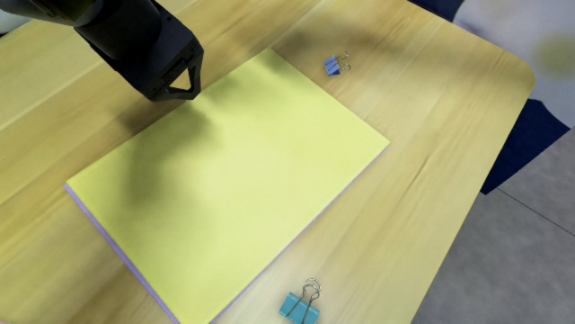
**Question:** For the teal binder clip at (302, 310) and the surface at (394, 57), which is farther from the camera?
**Answer:** The surface at (394, 57).

**Question:** Please verify whether the lens is less than 20 cm from the blue binder clip at (331, 64). Return a boolean.
**Answer:** False

**Question:** Estimate the distance from the camera to the purple paper sheet at (159, 300).
**Answer:** 31.8 cm.

**Question:** Measure the blue binder clip at (331, 64) to the teal binder clip at (302, 310), straight line.
**Answer:** 30.9 cm.

**Question:** Tell me how far into the scene the surface at (56, 319) sits, measured from the camera.
**Answer:** 30.6 cm.

**Question:** the yellow paper sheet at (257, 189) further than 24 cm from cam
Return a boolean.
**Answer:** True

